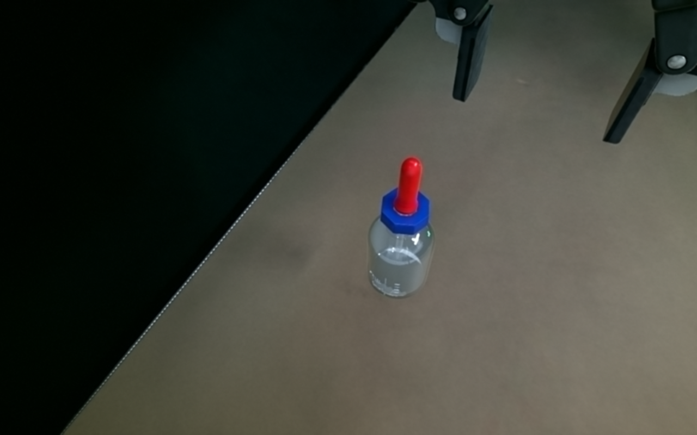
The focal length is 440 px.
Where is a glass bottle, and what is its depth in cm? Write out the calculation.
Pixel: (408, 267)
Endpoints: (367, 235), (433, 251)
Size in the image = √((433 − 367)² + (251 − 235)²) = 68 px
Physical size ≈ 5.3 cm
Distance from the camera = focal length × physical size ÷ size in the image = 440 × 5.3 ÷ 68 = 34.3 cm
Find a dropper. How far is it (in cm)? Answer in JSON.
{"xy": [410, 187], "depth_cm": 29.1}
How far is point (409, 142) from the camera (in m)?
0.502
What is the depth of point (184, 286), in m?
0.411
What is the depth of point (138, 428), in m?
0.340
